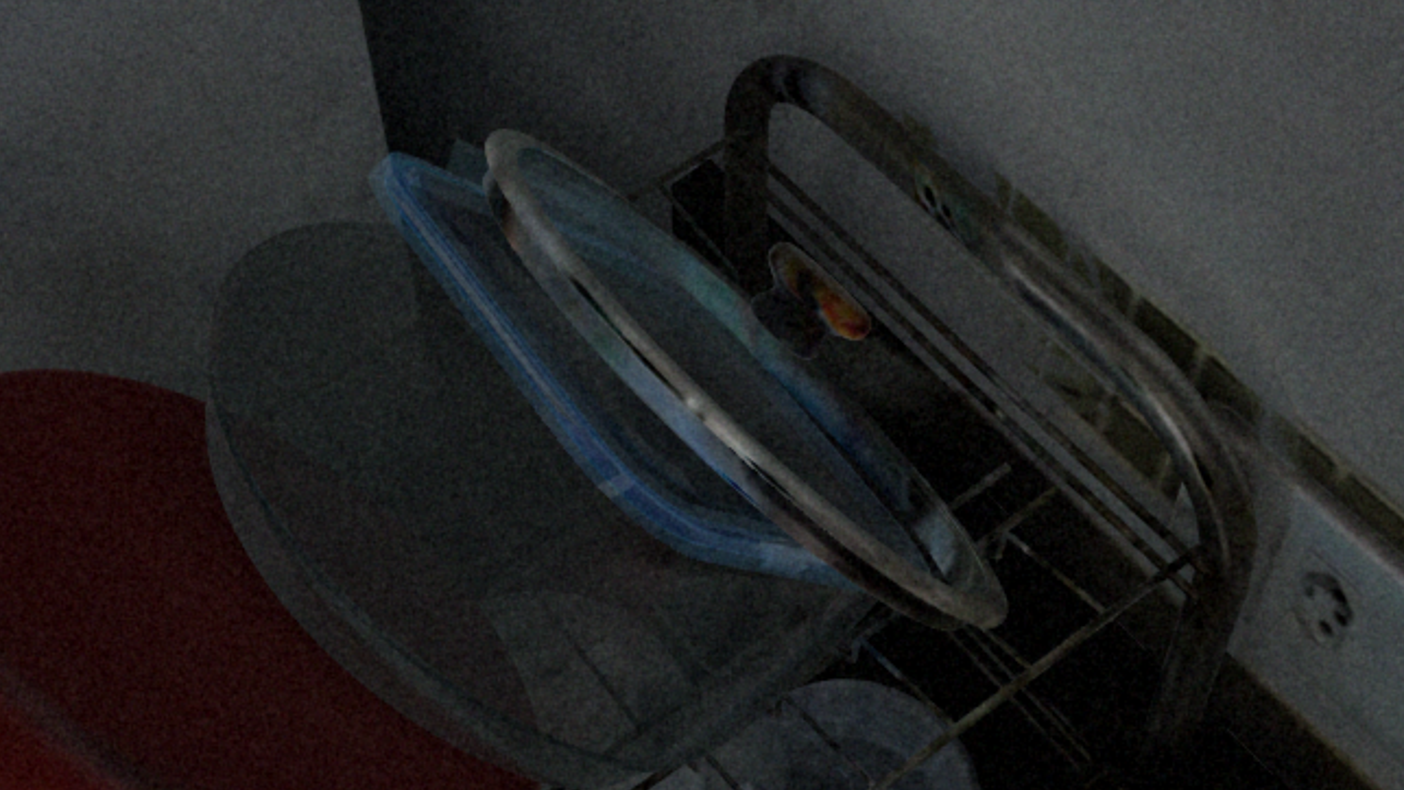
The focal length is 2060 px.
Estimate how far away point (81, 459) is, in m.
0.528
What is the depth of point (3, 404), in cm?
52.9
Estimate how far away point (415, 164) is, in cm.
56.6
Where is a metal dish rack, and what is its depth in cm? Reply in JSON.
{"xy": [913, 158], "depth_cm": 63.4}
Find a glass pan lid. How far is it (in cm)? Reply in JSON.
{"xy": [784, 457], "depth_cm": 51.3}
